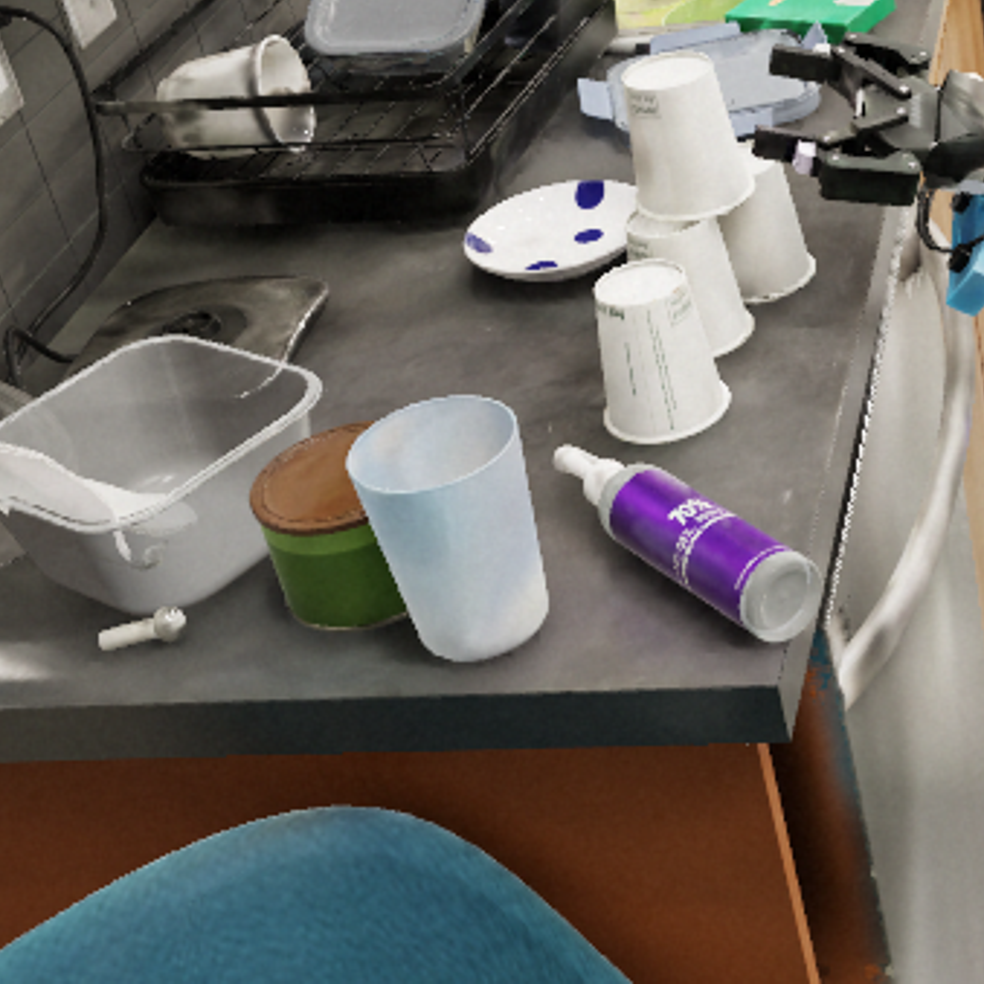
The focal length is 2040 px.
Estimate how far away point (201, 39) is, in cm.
176.6
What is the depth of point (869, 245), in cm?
142.1
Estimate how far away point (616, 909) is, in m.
1.157
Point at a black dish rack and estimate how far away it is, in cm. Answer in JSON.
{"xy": [387, 152], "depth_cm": 167.3}
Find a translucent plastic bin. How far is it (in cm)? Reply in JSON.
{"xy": [120, 436], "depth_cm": 126.9}
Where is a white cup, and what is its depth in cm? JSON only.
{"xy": [663, 94], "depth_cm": 125.8}
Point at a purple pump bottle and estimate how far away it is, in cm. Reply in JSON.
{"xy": [759, 590], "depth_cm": 103.2}
